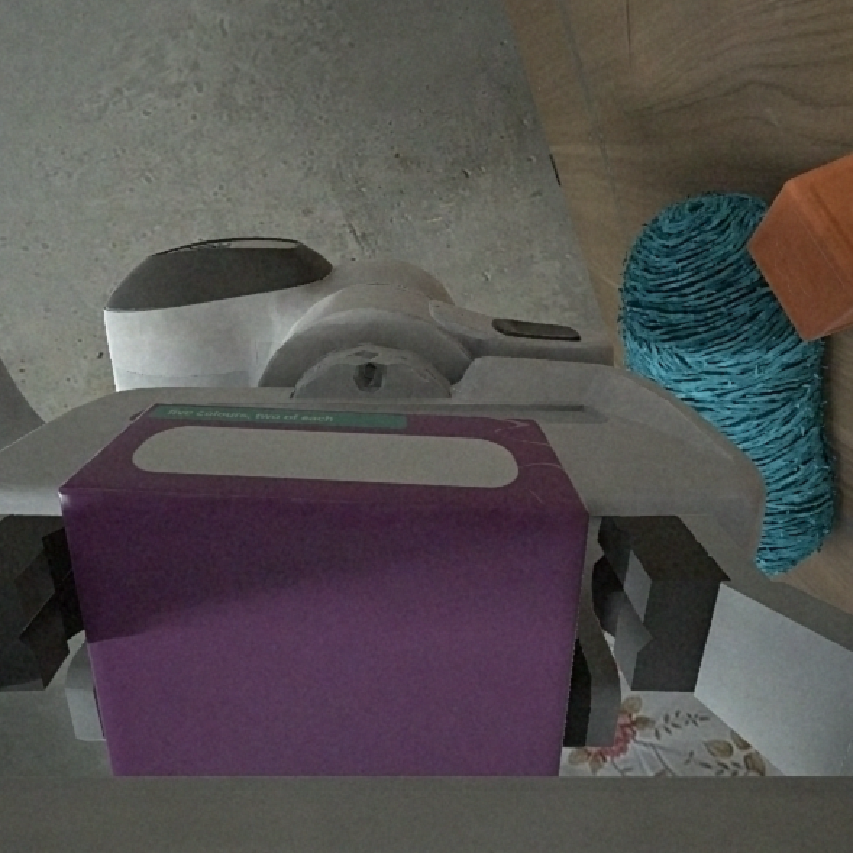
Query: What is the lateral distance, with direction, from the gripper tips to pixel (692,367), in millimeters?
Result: Best guess: 182 mm right.
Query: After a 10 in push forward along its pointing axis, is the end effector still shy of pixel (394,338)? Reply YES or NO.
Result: NO
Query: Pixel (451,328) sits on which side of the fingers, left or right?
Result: Right, judging by the image.
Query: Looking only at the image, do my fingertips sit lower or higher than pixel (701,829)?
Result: In the image, the fingertips appear higher than pixel (701,829).
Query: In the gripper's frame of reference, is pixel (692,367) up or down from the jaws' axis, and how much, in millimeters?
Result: You'd move 54 mm down.
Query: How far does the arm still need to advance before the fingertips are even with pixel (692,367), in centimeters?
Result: Something like 24.8 cm.
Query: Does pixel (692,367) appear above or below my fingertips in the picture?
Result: In the picture, pixel (692,367) is above the fingertips.
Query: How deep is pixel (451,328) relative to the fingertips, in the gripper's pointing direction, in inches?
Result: Looks like 4.8 in.
